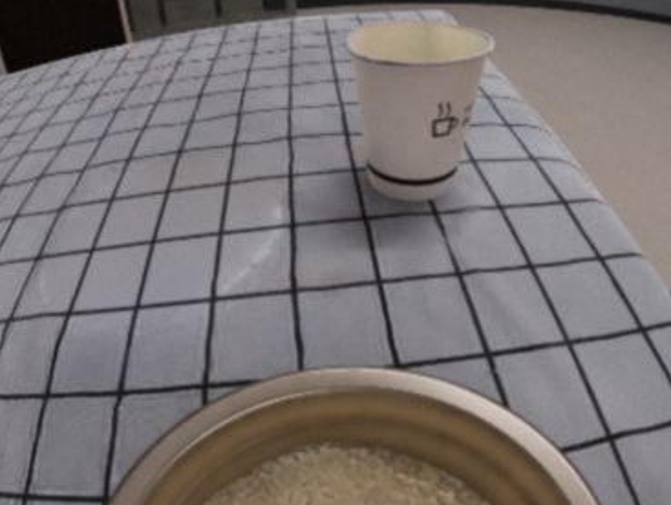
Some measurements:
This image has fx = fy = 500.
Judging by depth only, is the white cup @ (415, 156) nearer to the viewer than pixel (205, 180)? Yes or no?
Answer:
yes
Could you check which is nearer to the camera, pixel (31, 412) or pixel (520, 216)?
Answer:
pixel (31, 412)
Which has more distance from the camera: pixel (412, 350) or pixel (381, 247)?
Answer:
pixel (381, 247)
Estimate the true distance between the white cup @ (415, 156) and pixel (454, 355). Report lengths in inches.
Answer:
roughly 4.2 inches
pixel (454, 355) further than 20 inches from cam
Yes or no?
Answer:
no
